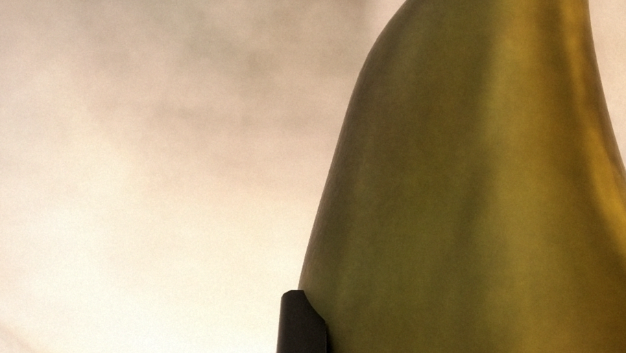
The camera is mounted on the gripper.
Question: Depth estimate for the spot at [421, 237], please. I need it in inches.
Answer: Looks like 5.6 inches.

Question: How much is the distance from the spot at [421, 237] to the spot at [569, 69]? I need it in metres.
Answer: About 0.033 metres apart.

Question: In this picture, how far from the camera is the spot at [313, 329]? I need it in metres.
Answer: 0.147 metres from the camera.

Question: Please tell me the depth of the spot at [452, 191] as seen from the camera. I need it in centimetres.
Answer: It's 14.3 centimetres away.

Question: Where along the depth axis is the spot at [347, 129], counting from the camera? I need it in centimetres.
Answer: Estimated at 16.3 centimetres.

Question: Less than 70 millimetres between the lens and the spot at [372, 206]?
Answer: No

